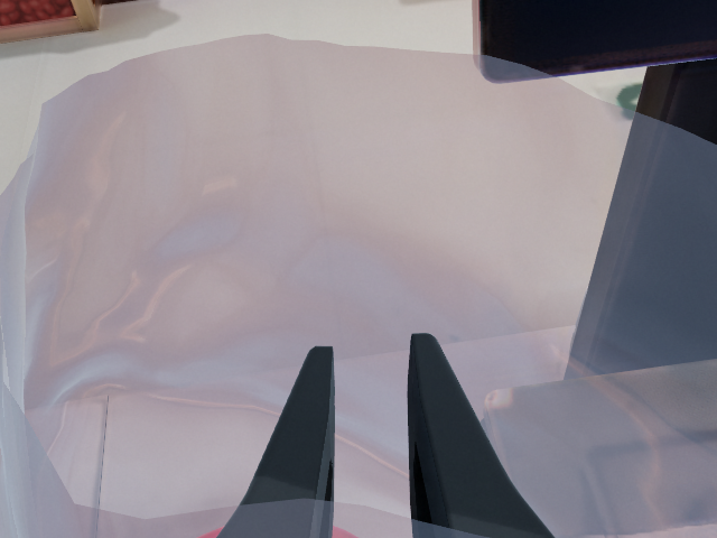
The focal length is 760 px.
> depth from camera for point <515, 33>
From the lens, point <515, 33> is about 24.6 cm away.
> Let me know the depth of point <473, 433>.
Point <473, 433> is at a depth of 8.7 cm.
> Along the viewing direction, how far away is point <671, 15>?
Point <671, 15> lies at roughly 24.7 cm from the camera.
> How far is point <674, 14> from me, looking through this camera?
Judging by eye, point <674, 14> is 24.7 cm from the camera.
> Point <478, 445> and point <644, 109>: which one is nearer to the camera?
From the camera's viewpoint, the closer of point <478, 445> and point <644, 109> is point <478, 445>.
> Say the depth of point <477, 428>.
The depth of point <477, 428> is 8.8 cm.
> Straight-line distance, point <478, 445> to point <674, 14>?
As the crow flies, point <478, 445> to point <674, 14> is 21.2 cm.
